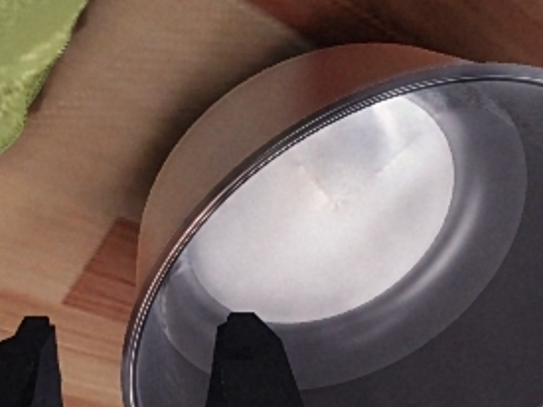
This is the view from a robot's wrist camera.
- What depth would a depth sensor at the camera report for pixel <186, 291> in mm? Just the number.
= 177
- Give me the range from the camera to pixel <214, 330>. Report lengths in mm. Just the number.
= 185
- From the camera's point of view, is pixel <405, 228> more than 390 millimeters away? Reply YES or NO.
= NO
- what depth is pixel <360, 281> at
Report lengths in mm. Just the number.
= 196
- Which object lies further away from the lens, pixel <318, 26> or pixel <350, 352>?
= pixel <350, 352>
